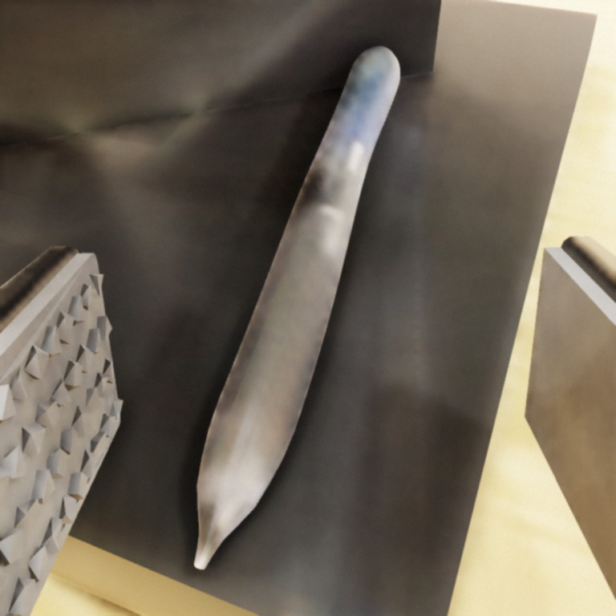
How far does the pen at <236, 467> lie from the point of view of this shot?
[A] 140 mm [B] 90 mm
B

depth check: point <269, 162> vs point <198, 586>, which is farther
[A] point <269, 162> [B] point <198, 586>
A

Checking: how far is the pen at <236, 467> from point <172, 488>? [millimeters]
14 mm

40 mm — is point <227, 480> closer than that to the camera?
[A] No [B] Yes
A

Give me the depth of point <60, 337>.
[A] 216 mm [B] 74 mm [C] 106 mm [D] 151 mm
B

